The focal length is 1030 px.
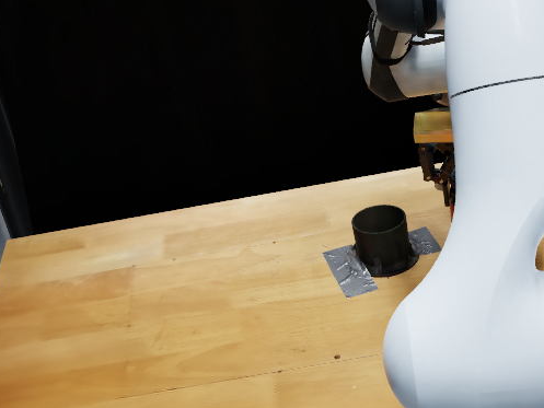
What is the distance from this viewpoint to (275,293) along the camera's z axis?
1.507m

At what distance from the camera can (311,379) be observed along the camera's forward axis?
1.340 meters

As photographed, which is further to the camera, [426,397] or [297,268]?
[297,268]

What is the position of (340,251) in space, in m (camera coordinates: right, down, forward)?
(0.105, 0.072, 1.569)

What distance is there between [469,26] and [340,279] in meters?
0.798

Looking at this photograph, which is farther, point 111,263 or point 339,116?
point 339,116

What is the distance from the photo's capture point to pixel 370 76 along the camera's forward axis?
1.246 meters

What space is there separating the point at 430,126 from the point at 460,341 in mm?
627

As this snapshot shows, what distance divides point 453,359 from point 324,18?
3.774 ft

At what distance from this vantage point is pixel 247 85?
1.902 meters

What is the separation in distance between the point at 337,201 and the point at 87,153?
0.549 metres

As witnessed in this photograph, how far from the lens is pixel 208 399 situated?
1.340 metres

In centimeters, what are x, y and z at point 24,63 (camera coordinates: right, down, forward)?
(-43.6, -24.7, 182.8)

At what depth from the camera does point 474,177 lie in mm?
748

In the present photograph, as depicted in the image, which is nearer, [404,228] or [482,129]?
[482,129]

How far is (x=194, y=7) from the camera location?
1.819 meters

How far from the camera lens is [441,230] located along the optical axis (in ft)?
5.156
